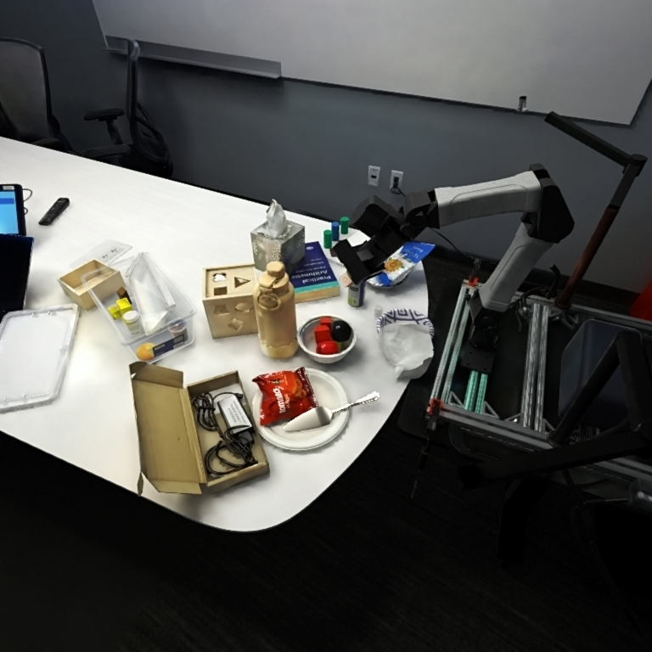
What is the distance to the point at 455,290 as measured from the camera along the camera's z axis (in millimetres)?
1290

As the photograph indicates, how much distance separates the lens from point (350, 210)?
2797 mm

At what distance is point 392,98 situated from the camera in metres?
2.234

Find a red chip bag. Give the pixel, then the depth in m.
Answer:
(283, 390), 0.965 m

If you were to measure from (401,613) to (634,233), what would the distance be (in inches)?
81.84

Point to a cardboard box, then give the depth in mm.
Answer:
(170, 443), 842 mm

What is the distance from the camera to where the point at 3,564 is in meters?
1.457

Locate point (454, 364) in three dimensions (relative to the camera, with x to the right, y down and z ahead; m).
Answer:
(0.315, 0.095, 1.038)

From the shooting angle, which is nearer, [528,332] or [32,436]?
[32,436]

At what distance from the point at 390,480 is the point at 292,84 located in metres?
2.165

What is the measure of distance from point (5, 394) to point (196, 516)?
583 mm

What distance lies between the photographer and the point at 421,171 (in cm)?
242.0

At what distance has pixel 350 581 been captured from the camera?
4.671 ft

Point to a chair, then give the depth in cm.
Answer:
[118,154], 236.4 cm

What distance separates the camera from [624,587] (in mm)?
1237

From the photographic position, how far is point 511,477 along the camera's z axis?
540 millimetres

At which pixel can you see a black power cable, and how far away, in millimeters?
(244, 437), 908 millimeters

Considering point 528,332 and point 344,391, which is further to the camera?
point 528,332

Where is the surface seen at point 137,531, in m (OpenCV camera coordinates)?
(-0.680, 0.745, 1.535)

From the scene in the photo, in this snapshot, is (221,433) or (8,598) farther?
(8,598)

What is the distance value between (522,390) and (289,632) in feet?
3.403

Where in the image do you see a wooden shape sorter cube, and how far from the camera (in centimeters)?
[236, 311], 109.6 centimeters
